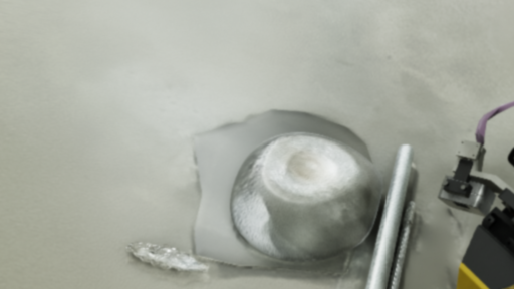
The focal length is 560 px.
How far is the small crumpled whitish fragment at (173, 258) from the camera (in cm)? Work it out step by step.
Physical size ≈ 10.2 cm
Opposite edges: (127, 246), (208, 267)
Size in the image = √((208 − 127)² + (267 − 246)²) = 84 px
Distance = focal length × physical size ÷ size in the image = 560 × 10.2 ÷ 84 = 68.0 cm
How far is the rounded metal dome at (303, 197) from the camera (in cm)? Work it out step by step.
Physical size ≈ 18.9 cm
Opposite edges: (233, 180), (376, 216)
Size in the image = √((376 − 233)² + (216 − 180)²) = 147 px
Distance = focal length × physical size ÷ size in the image = 560 × 18.9 ÷ 147 = 72.0 cm
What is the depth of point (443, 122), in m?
0.93
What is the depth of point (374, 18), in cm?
119.1
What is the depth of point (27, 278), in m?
0.64
